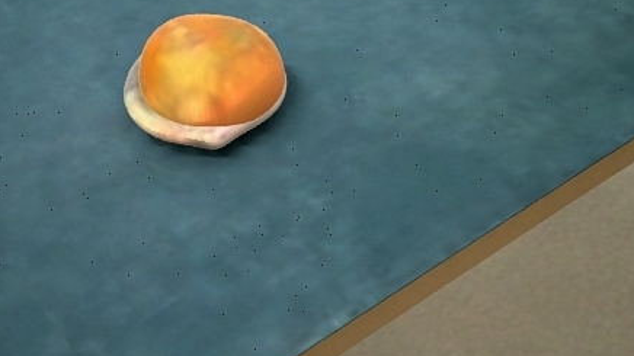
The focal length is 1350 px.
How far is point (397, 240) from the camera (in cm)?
69.4
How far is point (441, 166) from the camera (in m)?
0.73
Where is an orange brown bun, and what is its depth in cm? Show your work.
Location: (191, 57)
Endpoints: (194, 146), (218, 14)
Apparent size = √((218 - 194)² + (146 - 14)²) = 134 px
True size ≈ 7.6 cm
Depth = focal length × true size / apparent size = 1350 × 7.6 / 134 = 76.6 cm
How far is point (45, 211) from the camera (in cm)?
72.6
